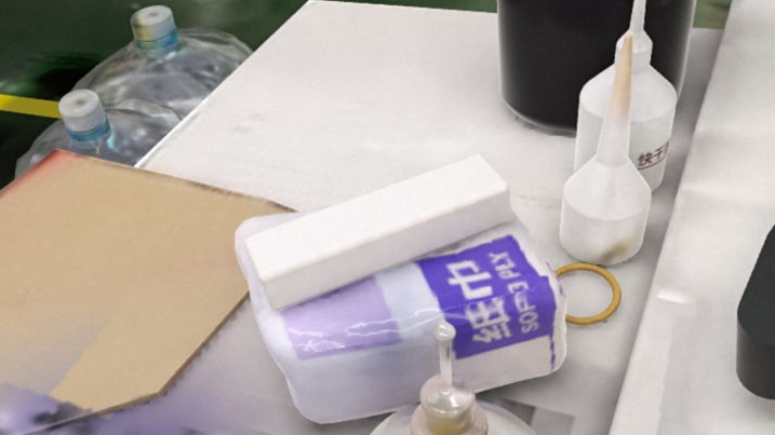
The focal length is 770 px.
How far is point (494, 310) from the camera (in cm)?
28.1
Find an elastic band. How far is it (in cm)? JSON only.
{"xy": [615, 306], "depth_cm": 35.2}
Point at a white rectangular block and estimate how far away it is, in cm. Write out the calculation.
Position in the image: (471, 209)
Edge pixels: (257, 275), (505, 180)
Size in pixels = √((505 - 257)² + (275 - 180)²) = 266 px
Real size ≈ 10.0 cm
Depth = focal length × real size / size in pixels = 770 × 10.0 / 266 = 28.9 cm
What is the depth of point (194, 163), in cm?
47.6
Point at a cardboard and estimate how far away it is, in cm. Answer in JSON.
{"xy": [58, 259], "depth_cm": 42.0}
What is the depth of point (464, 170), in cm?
30.1
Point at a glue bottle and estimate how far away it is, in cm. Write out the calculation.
Position in the image: (606, 184)
Edge pixels: (600, 264), (621, 47)
Size in pixels = √((621 - 600)² + (264 - 47)²) = 218 px
Real size ≈ 10.2 cm
Depth = focal length × real size / size in pixels = 770 × 10.2 / 218 = 36.0 cm
